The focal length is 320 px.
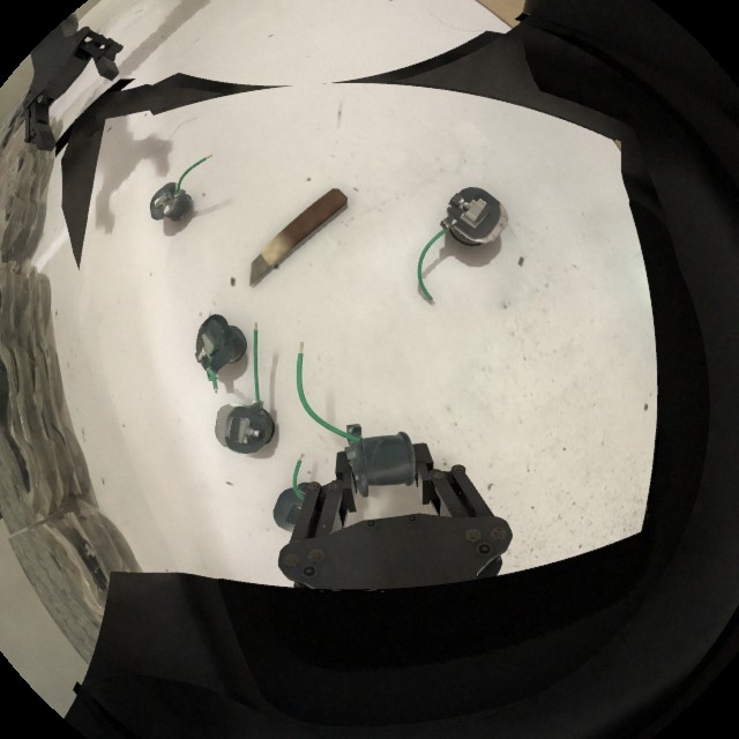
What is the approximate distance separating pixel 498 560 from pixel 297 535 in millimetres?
86

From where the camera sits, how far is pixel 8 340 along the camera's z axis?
9.28 inches

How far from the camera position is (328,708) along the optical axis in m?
0.013

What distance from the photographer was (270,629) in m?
0.014

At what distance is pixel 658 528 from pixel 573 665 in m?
0.012

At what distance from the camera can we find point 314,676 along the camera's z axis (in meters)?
0.014

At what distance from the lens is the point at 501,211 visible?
6.86 inches

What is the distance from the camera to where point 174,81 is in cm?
0.9

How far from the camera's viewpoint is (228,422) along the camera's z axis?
203 mm

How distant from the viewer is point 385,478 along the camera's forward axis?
156 millimetres

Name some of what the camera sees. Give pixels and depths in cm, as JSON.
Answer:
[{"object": "dark flanged cylinder", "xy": [395, 467], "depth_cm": 15.5}]

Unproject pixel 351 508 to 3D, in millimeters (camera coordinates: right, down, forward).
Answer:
(-9, 69, 148)

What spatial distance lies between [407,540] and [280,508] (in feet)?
0.431

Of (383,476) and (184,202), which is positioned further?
(184,202)

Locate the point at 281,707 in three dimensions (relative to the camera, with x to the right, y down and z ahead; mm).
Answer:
(-6, 25, 13)

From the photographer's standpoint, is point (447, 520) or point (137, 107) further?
point (447, 520)

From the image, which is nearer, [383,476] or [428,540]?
[428,540]
